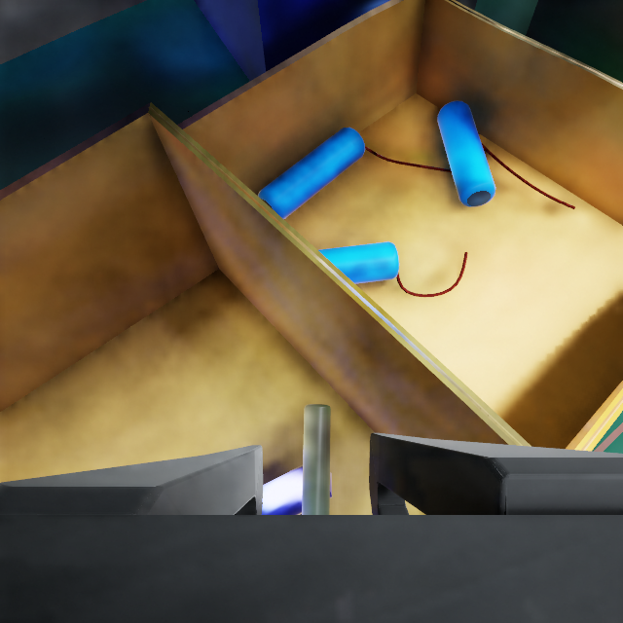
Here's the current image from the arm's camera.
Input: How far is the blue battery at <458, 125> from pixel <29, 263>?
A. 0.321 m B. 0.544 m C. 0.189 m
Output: C
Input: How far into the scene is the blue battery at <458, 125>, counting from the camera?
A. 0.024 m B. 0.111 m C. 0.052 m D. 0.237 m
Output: D
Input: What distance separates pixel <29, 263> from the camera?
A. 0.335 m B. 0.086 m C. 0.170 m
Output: C
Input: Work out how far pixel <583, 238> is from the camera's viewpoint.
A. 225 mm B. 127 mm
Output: A
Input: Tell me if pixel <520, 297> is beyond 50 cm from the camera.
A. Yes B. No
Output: B
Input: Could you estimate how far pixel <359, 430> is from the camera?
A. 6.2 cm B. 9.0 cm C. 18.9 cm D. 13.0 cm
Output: C
